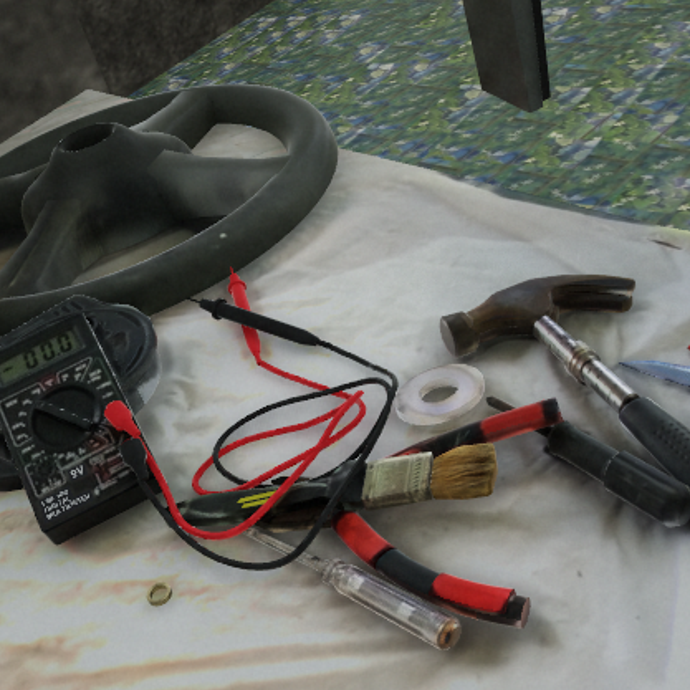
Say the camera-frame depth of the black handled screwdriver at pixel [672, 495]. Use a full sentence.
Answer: From where the picture was taken, the black handled screwdriver at pixel [672, 495] is about 40.2 cm away.
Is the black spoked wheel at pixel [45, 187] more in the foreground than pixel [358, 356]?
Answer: No.
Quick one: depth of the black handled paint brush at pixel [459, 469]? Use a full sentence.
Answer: The depth at the black handled paint brush at pixel [459, 469] is 44.3 cm.
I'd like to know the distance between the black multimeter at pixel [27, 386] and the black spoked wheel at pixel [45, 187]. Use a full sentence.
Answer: A string stretched from the black multimeter at pixel [27, 386] to the black spoked wheel at pixel [45, 187] would measure 30.9 cm.
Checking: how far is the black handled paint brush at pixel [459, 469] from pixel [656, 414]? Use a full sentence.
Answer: Pixel [656, 414] lies at a distance from the black handled paint brush at pixel [459, 469] of about 9.8 cm.
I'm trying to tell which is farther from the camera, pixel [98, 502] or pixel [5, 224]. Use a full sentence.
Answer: Between pixel [98, 502] and pixel [5, 224], the object deeper in the scene is pixel [5, 224].
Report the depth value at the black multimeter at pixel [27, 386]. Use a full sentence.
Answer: The camera is separated from the black multimeter at pixel [27, 386] by 53.2 cm.
